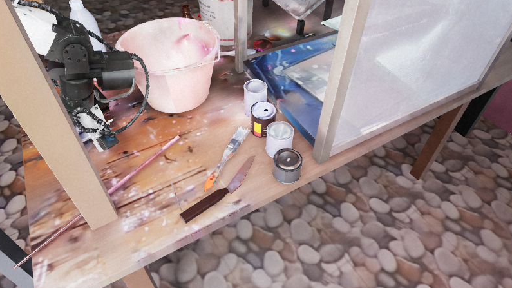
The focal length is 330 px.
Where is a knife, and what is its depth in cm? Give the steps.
Position in the image: (234, 182)
Edge pixels: (184, 221), (250, 167)
Apparent span = √((250 − 184)² + (221 − 167)²) = 85 px
True span ≈ 17.4 cm
Distance from the camera = focal length × true span / apparent span = 330 × 17.4 / 85 = 67.6 cm
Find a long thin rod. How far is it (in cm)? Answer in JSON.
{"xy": [131, 174], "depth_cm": 67.5}
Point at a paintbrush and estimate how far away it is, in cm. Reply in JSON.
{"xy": [229, 149], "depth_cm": 72.5}
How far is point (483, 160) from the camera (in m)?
1.624
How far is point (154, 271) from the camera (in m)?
1.223
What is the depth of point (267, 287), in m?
1.186
